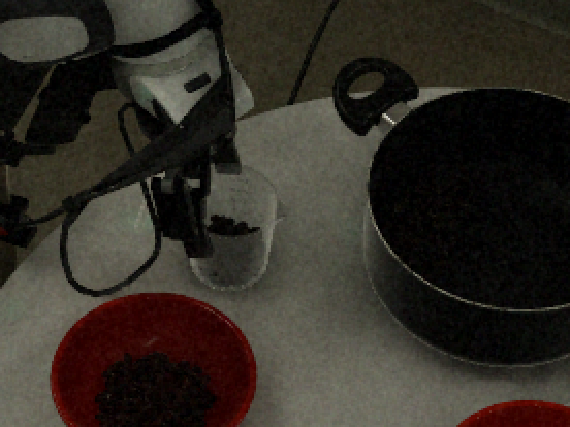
Question: what depth is the pot seen at (564, 166) at
Measure in cm. Digits only.
Answer: 186

Question: What's the camera's distance to the point at (529, 413)? Measure in cm. Digits only.
Answer: 165

Question: I need the actual distance from the measuring cup seen at (236, 254) to the point at (310, 337), not the on-screen one. Measure in cm. Digits only.
Answer: 10

Question: What's the camera's distance to the measuring cup seen at (236, 254)? Measure in cm. Digits only.
Answer: 174

Question: which one is more distant the point at (201, 234) or the point at (542, 23)
Answer: point at (542, 23)

Question: How far is the point at (230, 71) from me, looking through this camera? Measure in cm. Digits only.
Answer: 156

